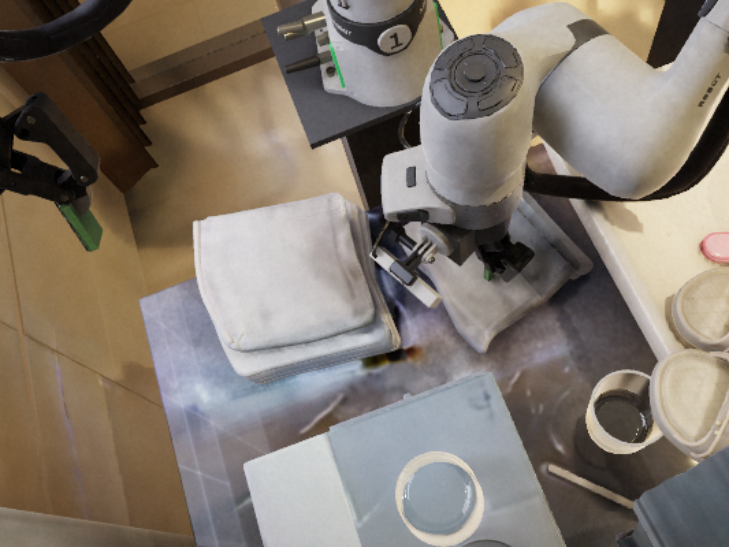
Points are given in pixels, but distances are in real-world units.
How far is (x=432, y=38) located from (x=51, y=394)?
0.736m

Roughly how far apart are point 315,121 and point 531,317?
1.263 ft

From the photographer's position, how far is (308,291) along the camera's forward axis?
80.7 cm

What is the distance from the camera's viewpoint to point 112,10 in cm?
48.8

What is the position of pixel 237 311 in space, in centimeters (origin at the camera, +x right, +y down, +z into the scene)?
(-13.9, 4.1, 80.3)

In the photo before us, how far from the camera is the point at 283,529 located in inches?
26.07

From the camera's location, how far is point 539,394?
31.94 inches

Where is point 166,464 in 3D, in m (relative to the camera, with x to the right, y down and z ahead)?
(-0.381, 0.367, 1.410)

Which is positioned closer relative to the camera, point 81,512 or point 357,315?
point 357,315

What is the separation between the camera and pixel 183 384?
88.0 cm

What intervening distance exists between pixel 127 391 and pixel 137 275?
0.402 meters

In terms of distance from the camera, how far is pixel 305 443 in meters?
0.689

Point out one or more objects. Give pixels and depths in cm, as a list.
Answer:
- pink scrub brush (721, 244): 76.6 cm
- towel (311, 278): 81.2 cm

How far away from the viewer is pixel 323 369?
0.860 meters

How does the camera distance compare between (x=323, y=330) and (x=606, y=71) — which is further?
(x=323, y=330)

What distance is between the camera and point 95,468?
1115 mm

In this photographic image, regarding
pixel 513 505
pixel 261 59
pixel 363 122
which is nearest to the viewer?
pixel 513 505

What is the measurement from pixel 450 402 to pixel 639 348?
0.263 meters
